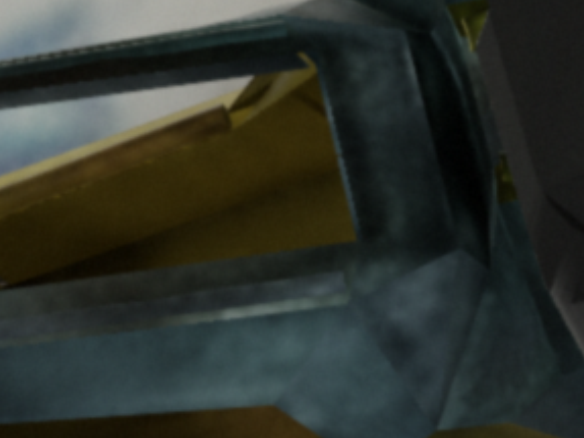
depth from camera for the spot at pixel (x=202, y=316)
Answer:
0.337 metres
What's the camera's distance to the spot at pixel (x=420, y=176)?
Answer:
0.344 metres
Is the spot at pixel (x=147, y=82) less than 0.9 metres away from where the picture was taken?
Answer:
yes
